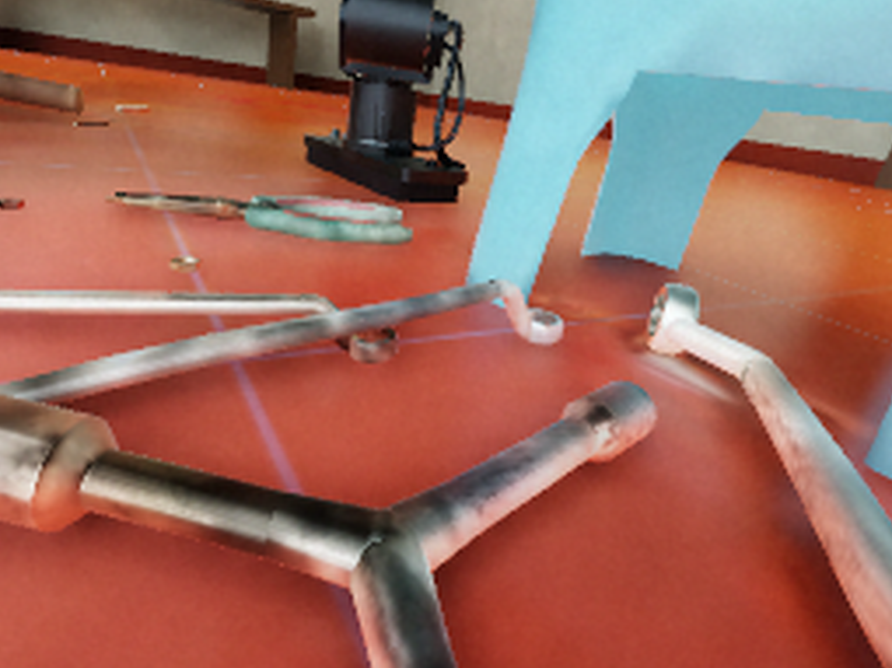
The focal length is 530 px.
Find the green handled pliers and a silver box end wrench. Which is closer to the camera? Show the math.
Green handled pliers: at (383, 229), depth ≈ 30.2 cm
Silver box end wrench: at (134, 302), depth ≈ 16.0 cm
Depths: 16.0 < 30.2
Closer: silver box end wrench
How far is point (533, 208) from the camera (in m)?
0.220
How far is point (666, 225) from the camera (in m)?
0.350
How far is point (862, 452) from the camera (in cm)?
16.5
